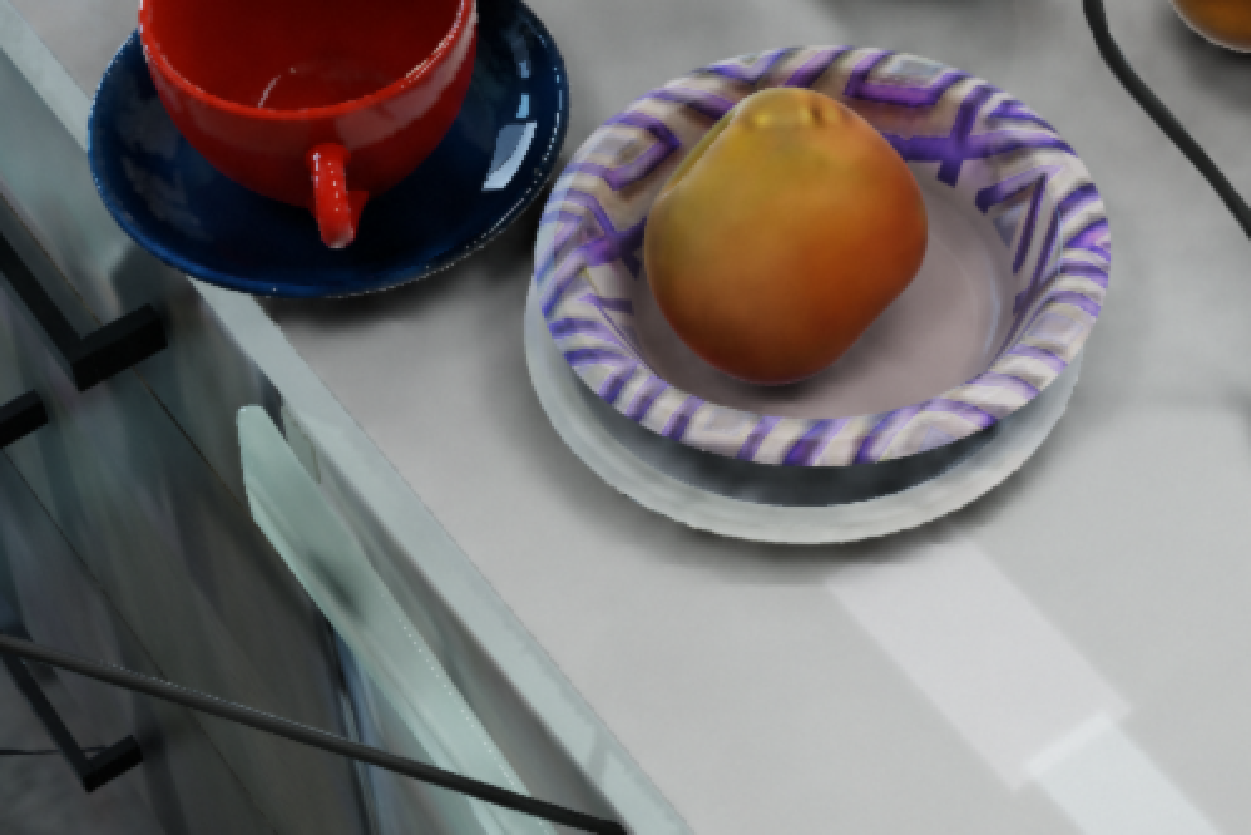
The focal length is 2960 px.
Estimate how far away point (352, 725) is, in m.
1.037
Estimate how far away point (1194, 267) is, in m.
0.824
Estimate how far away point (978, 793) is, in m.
0.718
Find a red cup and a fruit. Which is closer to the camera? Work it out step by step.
Red cup: pixel (274, 46), depth ≈ 85.5 cm
Fruit: pixel (841, 229), depth ≈ 76.3 cm
Compare the depths: 76.3 < 85.5
Closer to the camera: fruit
